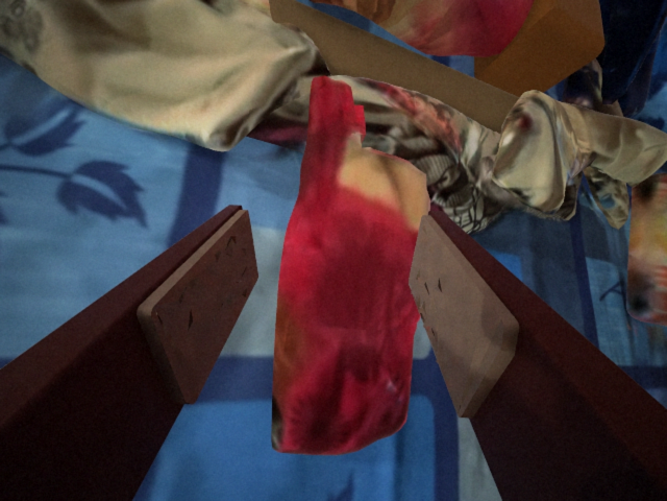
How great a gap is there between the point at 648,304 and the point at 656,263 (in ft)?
0.16

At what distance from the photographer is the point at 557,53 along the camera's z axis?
246 millimetres

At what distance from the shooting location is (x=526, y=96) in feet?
0.75

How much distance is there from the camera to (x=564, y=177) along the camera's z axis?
0.24 meters

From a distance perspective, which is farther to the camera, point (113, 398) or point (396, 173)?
point (396, 173)

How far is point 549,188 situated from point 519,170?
0.04 metres

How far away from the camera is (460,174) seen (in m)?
0.22

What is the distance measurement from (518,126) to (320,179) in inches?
7.34

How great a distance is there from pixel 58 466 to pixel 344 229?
116mm

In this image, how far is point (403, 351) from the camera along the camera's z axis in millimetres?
136

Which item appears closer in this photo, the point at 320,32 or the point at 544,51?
the point at 320,32

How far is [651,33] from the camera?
0.834ft

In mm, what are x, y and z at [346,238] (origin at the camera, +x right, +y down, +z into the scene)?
(7, -6, 131)

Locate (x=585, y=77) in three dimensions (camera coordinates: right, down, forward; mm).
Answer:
(315, -216, 311)

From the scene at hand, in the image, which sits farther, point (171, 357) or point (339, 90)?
point (339, 90)

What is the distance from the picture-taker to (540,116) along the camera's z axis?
8.27 inches

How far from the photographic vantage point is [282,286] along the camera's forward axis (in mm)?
144

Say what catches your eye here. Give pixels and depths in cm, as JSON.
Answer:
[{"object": "red cloth", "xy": [352, 191], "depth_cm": 12.8}]
